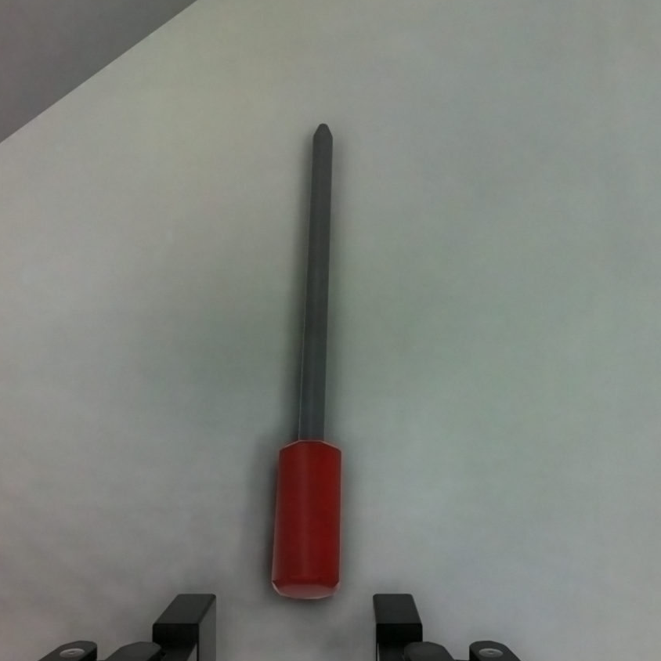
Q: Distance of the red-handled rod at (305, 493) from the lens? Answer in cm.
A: 17.2
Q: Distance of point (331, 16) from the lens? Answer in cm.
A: 26.9
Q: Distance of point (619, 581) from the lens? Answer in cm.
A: 17.6
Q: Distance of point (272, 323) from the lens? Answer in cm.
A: 21.1
